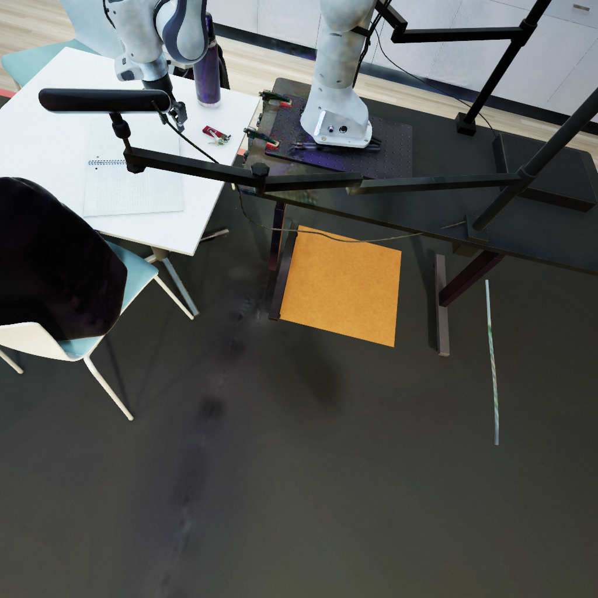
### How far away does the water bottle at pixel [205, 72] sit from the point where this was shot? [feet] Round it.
Around 4 feet.

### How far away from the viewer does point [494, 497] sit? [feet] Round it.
Around 5 feet.

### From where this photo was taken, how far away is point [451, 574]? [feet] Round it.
Around 4 feet.

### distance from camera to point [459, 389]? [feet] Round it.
Around 5 feet.

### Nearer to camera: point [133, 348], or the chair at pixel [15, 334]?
The chair at pixel [15, 334].

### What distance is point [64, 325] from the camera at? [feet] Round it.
Around 3 feet.

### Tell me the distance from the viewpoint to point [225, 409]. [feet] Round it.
Around 5 feet.

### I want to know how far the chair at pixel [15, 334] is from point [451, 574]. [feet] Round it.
Around 5 feet.

